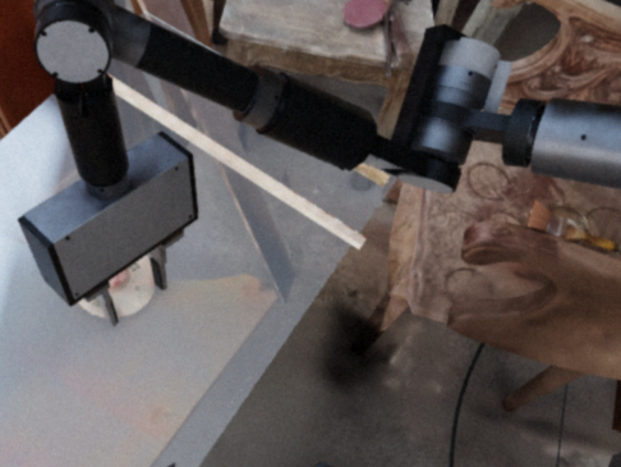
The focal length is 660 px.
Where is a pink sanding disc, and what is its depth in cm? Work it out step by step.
Location: (363, 7)
Opposite edges: (344, 12), (384, 12)
Span in pixels = 384 - 344 = 40 px
Physical span: about 8.7 cm
Depth = focal length * physical span / span in pixels = 660 * 8.7 / 40 = 143.5 cm
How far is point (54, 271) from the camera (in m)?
0.55
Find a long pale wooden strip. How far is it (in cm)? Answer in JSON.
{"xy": [132, 97], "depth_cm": 80.8}
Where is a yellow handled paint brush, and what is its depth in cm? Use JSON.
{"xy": [542, 224], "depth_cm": 125.0}
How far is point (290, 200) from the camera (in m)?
0.78
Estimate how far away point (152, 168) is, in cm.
56.8
